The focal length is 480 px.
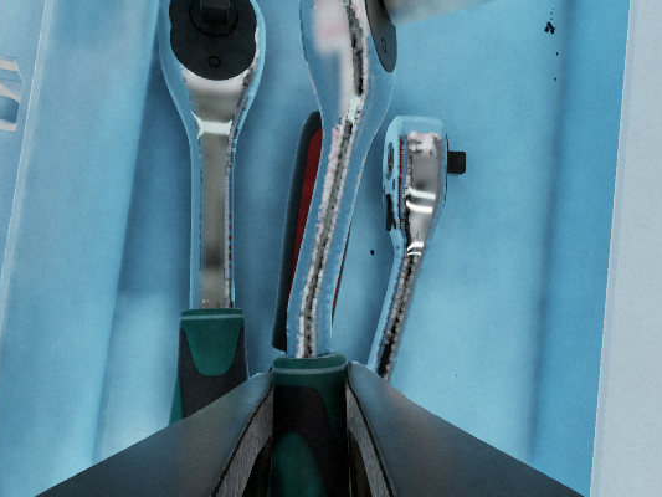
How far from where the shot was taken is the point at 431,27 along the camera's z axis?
0.159 metres

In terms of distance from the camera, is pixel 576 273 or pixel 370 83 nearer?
pixel 370 83

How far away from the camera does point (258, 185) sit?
142 mm

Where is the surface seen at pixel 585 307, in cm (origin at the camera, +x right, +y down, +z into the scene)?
(8.0, 1.9, 15.0)

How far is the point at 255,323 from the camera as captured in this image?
14.0cm

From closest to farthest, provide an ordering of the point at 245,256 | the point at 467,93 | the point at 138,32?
1. the point at 138,32
2. the point at 245,256
3. the point at 467,93

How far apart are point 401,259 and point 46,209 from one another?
89 mm

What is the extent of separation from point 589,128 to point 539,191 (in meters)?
0.025

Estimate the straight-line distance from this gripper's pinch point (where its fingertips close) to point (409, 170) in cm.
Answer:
6.2

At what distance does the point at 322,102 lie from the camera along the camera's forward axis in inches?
3.69

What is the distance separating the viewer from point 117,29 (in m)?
0.096

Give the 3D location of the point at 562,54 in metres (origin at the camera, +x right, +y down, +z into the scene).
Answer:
(0.083, -0.070, 0.173)

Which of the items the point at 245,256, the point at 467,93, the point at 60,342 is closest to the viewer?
the point at 60,342

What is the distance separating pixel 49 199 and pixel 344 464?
69 mm

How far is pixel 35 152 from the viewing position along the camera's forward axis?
0.212 ft

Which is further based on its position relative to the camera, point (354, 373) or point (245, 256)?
point (245, 256)

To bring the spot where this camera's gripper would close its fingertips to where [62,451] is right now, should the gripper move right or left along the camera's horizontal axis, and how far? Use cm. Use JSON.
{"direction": "left", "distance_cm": 5.1}

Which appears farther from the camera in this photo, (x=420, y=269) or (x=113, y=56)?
(x=420, y=269)

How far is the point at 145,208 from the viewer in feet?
0.435

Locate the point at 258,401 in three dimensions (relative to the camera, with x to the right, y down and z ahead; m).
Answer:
(-0.012, 0.025, 0.077)

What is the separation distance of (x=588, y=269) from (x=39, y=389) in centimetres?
14.9

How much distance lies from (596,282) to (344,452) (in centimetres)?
10.1

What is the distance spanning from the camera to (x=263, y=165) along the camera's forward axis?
0.142m

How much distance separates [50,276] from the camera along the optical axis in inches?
3.01

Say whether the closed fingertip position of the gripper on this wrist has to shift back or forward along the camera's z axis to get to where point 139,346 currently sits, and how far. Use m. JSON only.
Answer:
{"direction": "forward", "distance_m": 0.031}

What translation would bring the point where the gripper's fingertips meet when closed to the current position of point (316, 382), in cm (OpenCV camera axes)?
(0.1, -0.6, -1.1)

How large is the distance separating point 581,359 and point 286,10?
141 millimetres
